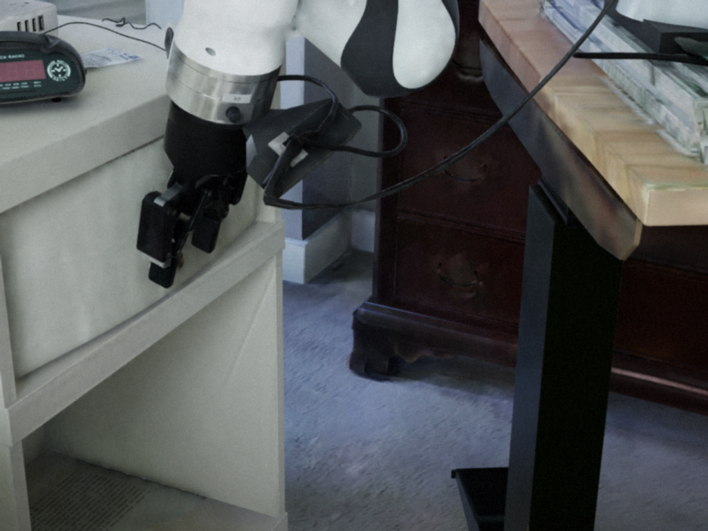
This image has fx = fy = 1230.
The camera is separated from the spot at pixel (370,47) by 0.91 m.
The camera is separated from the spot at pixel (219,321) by 1.38 m.
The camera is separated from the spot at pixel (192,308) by 1.17 m.
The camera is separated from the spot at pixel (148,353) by 1.44 m.
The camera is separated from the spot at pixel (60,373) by 1.00 m.
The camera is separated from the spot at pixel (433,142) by 1.85 m.
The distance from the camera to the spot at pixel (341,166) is 2.43 m.
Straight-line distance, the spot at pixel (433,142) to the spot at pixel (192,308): 0.77 m.
